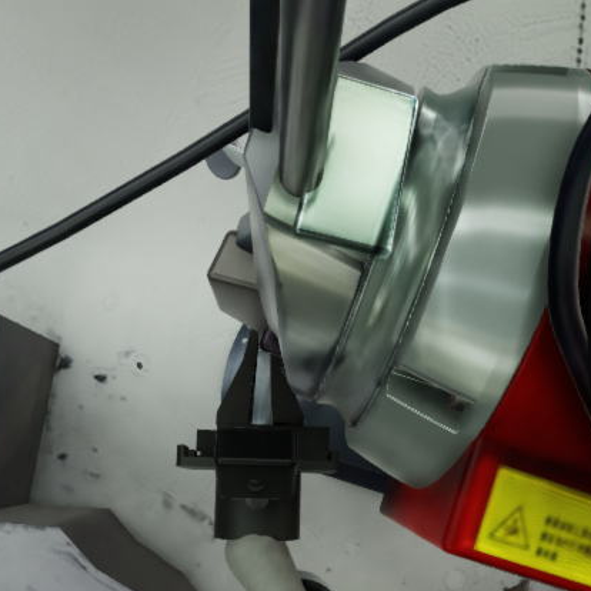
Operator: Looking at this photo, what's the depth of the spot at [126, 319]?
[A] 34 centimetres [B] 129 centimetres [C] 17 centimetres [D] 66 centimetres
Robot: D
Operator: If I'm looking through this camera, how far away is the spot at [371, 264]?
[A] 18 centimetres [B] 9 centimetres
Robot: A
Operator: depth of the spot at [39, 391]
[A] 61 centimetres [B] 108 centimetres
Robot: A
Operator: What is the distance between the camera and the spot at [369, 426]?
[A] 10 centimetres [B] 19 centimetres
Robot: B
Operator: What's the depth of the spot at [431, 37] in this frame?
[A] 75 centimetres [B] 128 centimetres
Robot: A
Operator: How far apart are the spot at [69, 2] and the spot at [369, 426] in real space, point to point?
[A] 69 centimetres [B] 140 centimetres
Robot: A
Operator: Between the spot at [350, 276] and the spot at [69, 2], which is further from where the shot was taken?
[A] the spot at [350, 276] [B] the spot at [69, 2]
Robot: B
